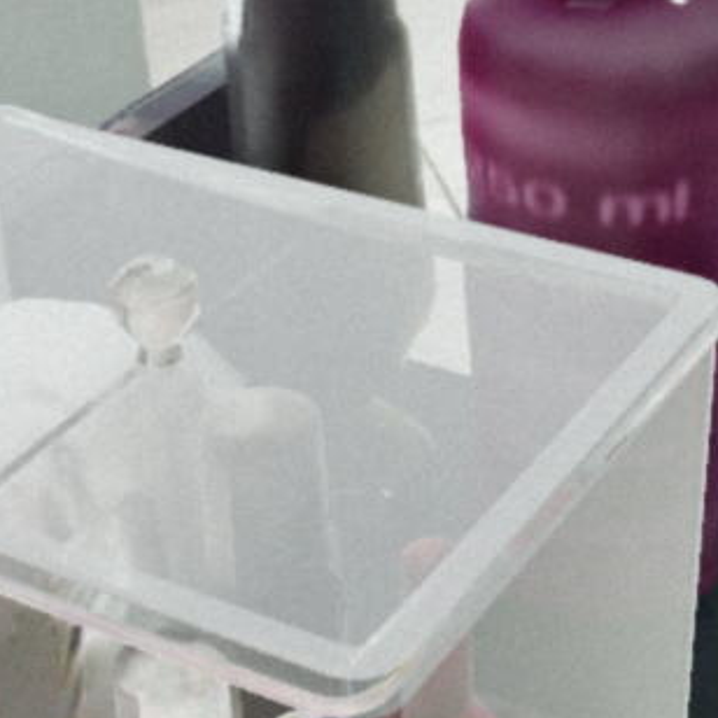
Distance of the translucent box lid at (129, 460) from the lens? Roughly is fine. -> 29 cm
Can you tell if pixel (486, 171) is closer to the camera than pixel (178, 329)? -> No
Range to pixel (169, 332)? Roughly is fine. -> 31 cm
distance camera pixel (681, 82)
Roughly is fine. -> 35 cm
